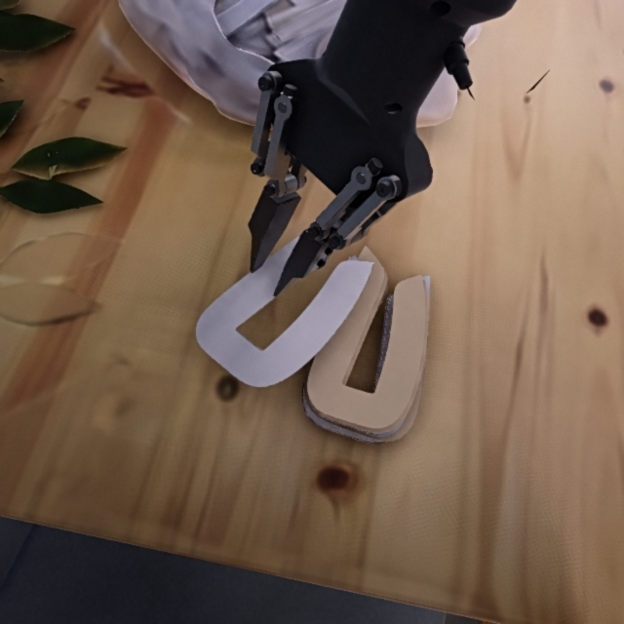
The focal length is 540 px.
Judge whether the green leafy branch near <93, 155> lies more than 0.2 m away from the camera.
Yep
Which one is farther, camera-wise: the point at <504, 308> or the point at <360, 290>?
point at <504, 308>
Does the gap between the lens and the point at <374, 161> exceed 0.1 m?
Yep
